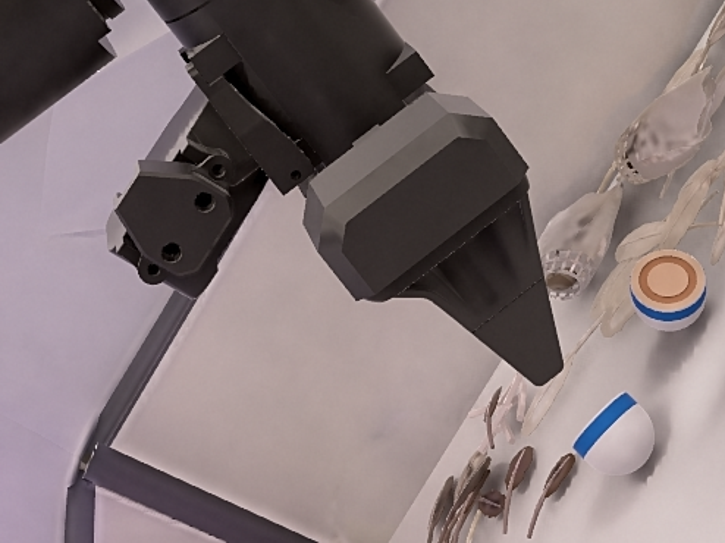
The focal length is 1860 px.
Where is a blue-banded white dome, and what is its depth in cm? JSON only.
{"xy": [627, 427], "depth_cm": 62.9}
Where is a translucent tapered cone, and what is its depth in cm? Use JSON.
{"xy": [587, 229], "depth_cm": 74.2}
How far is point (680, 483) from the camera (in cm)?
61.6
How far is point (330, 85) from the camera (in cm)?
57.1
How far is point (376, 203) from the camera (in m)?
0.513
